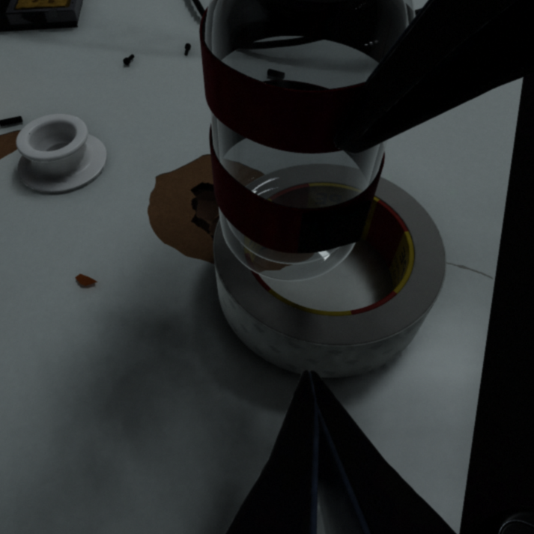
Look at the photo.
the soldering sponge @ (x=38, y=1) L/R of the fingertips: left
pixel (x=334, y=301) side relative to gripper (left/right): right
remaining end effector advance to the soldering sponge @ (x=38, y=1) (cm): 38.4
